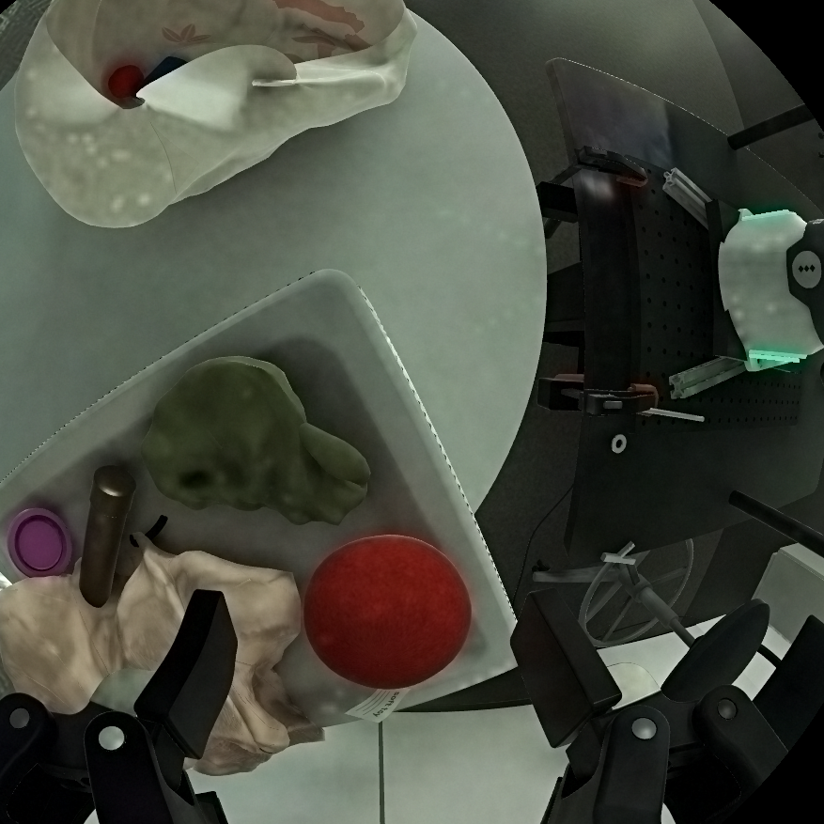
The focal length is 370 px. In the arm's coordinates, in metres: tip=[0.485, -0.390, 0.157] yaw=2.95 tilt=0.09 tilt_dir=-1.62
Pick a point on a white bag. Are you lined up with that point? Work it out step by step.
White bag: pixel (121, 163)
Going straight down, the gripper lands at: (373, 486)
Error right in the picture ≈ -0.129 m
Error up in the picture ≈ 0.170 m
Picture right, in the arm's axes = (cos(yaw), sin(yaw)) = (cos(2.95), sin(2.95)) = (-0.982, 0.190)
Picture up, in the arm's axes = (-sin(yaw), cos(yaw)) = (-0.190, -0.982)
Move = error right * picture right + error up * picture up = -0.129 * (-0.982, 0.190) + 0.170 * (-0.190, -0.982) = (0.094, -0.191) m
New position = tip + move = (0.485, -0.390) + (0.094, -0.191) = (0.579, -0.581) m
Length of the move = sqrt(0.094^2 + (-0.191)^2) = 0.213 m
Lined up (within 0.02 m)? 0.213 >= 0.02, so no
